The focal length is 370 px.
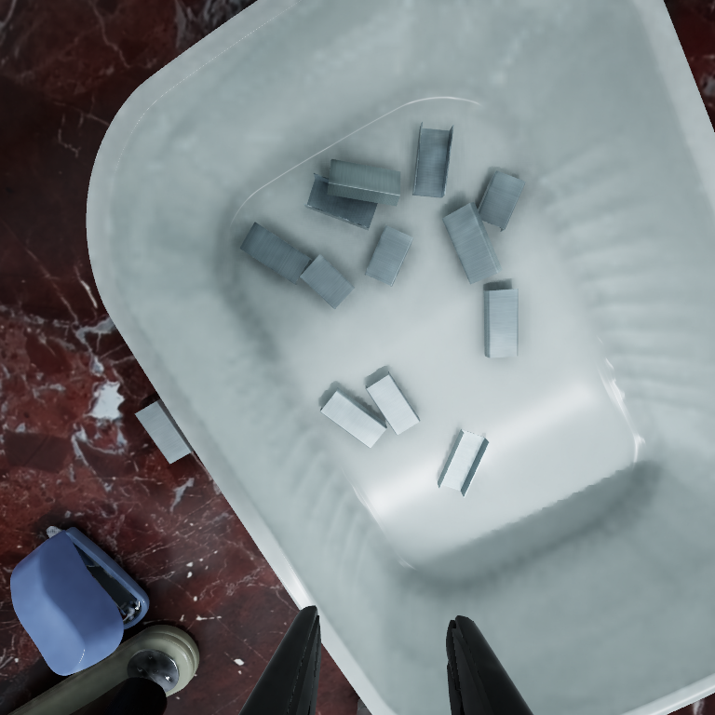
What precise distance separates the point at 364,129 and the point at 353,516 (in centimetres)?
17.2

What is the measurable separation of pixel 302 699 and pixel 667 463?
0.184m

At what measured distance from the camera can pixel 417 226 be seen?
160mm

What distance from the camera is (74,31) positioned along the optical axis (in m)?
0.152

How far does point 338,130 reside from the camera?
151 millimetres

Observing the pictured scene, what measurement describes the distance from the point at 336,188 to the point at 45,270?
5.46 inches

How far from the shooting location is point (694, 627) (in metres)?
0.136

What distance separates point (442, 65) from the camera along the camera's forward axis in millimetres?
138

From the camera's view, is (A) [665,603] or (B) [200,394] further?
(A) [665,603]

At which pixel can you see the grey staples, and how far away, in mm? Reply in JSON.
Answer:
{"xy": [460, 474], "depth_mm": 179}

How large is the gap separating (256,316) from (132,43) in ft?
0.396

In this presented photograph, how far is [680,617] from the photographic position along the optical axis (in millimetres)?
142

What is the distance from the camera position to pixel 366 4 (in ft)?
0.339

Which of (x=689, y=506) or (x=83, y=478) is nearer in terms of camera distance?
(x=689, y=506)

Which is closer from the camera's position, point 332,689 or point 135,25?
point 135,25

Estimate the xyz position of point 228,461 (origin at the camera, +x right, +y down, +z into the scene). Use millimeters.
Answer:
(-39, 32, 113)

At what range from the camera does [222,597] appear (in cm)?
19.7

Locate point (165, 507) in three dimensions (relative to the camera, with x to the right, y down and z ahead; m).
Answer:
(-0.098, 0.077, 0.188)

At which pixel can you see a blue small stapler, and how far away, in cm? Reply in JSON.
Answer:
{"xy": [66, 574], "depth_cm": 17.2}
